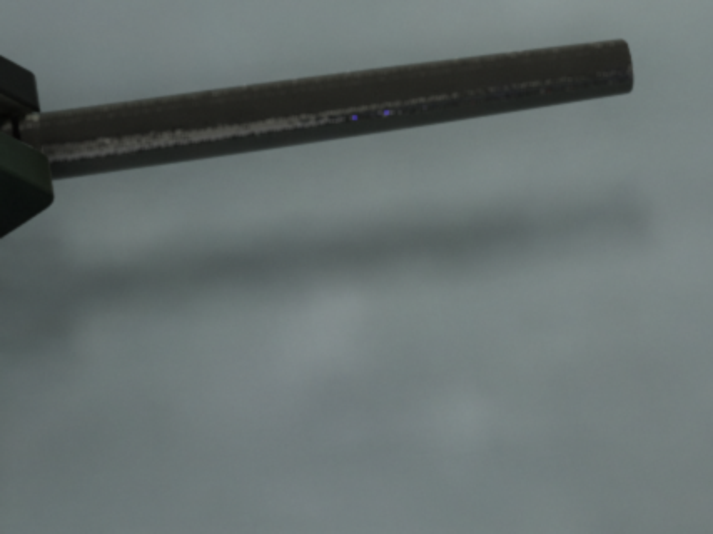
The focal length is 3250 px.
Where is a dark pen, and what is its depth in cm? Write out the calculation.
Position in the image: (79, 154)
Opposite edges: (43, 147), (632, 63)
Span in pixels = sqrt((632 - 43)^2 + (147 - 63)^2) = 595 px
Actual span ≈ 8.2 cm
Depth = focal length * actual span / span in pixels = 3250 * 8.2 / 595 = 44.8 cm
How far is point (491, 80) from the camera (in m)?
0.453
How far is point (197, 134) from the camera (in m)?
0.447
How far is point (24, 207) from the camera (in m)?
0.441
